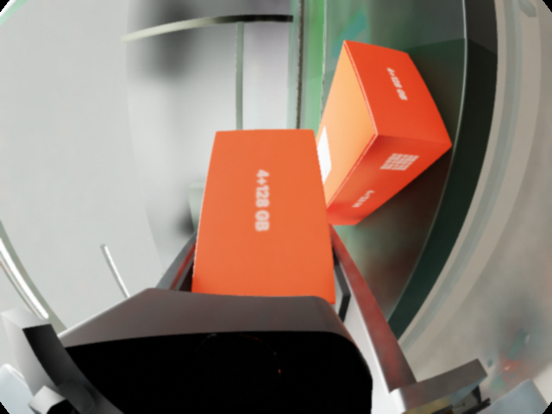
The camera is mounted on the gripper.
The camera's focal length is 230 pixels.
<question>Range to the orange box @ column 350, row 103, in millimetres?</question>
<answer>137 millimeters.</answer>
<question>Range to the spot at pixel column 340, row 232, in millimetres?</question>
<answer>338 millimeters.</answer>
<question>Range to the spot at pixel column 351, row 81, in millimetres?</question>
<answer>131 millimeters.</answer>
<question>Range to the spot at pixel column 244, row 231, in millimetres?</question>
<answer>92 millimeters.</answer>
